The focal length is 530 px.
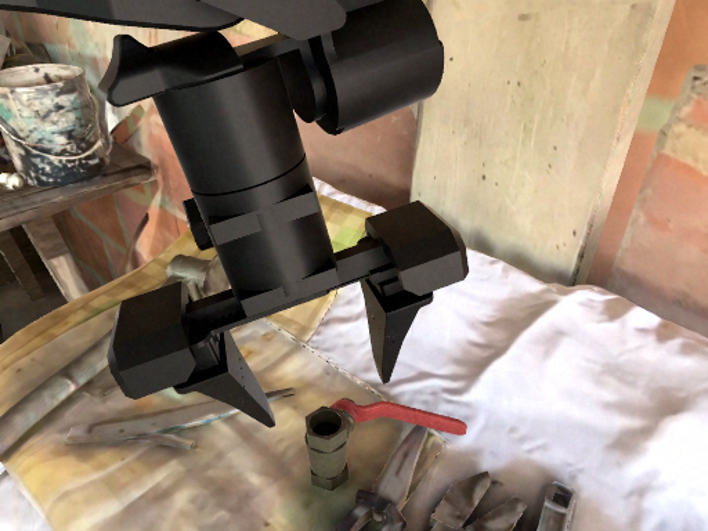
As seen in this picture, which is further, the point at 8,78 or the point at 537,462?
the point at 8,78

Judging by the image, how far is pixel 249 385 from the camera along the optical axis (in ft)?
0.978

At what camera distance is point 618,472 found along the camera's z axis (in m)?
0.362

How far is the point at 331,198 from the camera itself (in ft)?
1.839

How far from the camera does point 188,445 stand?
38.2cm

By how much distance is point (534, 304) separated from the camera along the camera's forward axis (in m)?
0.438

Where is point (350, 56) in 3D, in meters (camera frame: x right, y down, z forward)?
(-0.002, -0.091, 0.232)

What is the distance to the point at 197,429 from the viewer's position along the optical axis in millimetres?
402

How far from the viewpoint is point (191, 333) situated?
0.270 m

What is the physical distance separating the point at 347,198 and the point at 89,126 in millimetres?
586

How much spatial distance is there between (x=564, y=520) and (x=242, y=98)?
0.314 meters

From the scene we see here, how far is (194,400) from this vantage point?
1.392 ft

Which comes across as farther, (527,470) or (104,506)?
(527,470)

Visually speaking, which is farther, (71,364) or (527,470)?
(71,364)

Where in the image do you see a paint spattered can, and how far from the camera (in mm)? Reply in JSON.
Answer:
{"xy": [53, 151], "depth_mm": 900}

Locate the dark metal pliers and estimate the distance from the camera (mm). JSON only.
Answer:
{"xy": [457, 512], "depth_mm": 341}

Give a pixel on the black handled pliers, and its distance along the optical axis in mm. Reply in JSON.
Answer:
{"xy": [382, 495], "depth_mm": 347}

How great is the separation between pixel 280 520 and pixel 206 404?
113 millimetres

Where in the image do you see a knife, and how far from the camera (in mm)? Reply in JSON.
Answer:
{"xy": [165, 418], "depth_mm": 405}

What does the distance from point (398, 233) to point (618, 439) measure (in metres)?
0.230

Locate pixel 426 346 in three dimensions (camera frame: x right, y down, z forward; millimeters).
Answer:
(62, 69, 453)

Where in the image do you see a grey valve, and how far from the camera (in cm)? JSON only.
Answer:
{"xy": [331, 461], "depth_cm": 34.8}
